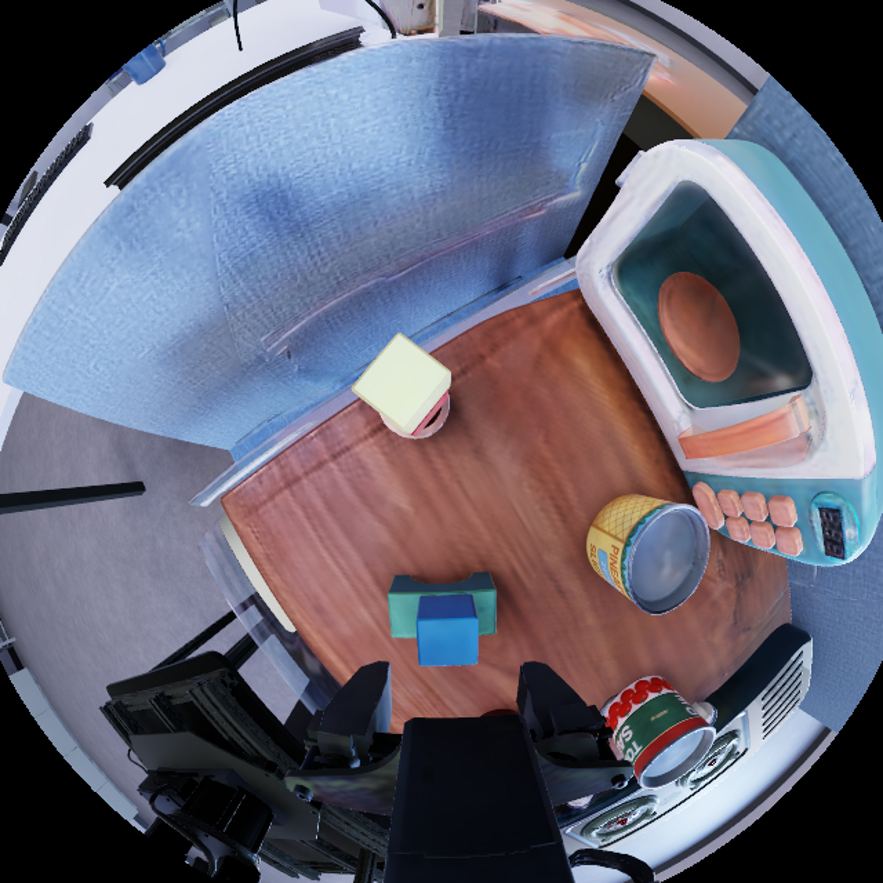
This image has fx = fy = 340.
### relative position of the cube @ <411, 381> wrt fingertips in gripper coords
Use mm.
left by 18 mm, then up by 124 mm, then forward by 14 mm

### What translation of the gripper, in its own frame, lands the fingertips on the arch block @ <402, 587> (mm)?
left by 28 mm, then up by 17 mm, then forward by 64 mm

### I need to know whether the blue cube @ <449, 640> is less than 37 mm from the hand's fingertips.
yes

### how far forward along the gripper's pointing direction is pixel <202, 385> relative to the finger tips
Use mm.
~189 mm

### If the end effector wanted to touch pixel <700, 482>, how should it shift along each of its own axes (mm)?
right by 168 mm, then up by 73 mm, then forward by 62 mm

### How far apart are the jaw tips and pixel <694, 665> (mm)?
~263 mm

